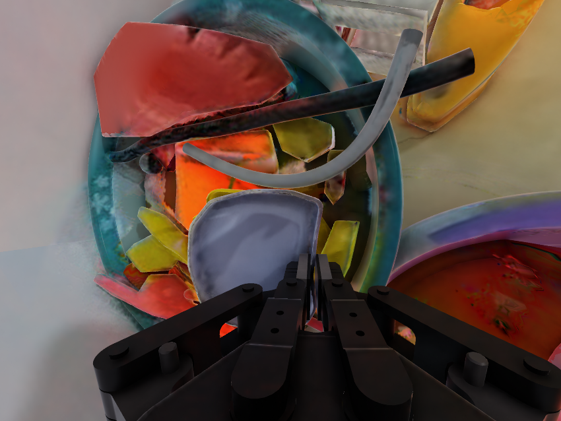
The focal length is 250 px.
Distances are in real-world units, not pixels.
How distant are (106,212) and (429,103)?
388 millimetres

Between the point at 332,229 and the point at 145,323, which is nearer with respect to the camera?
the point at 332,229

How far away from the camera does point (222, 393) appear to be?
59 mm

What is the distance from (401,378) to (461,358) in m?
0.035

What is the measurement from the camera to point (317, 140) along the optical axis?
21.7cm

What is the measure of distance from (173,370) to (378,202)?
6.00 inches

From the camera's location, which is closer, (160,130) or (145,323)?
(160,130)

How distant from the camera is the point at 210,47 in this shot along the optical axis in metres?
0.221

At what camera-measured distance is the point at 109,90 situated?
0.276m

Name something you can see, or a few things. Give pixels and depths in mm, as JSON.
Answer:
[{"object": "grey tube", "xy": [311, 178], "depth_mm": 186}, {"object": "yellow angular toy", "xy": [156, 255], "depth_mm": 302}, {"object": "red toy", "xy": [169, 300], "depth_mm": 303}]

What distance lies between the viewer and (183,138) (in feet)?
0.843

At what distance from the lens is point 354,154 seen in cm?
16.2

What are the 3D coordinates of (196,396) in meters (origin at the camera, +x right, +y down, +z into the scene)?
(-0.020, 0.044, 0.059)

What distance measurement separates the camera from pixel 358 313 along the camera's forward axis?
0.078m

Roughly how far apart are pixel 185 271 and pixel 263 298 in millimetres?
224

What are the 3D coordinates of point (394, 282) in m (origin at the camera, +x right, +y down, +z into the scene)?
(0.106, 0.067, 0.226)

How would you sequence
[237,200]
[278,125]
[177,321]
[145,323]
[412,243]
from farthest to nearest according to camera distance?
[145,323] > [278,125] > [412,243] > [237,200] > [177,321]

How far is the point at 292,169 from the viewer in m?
0.248
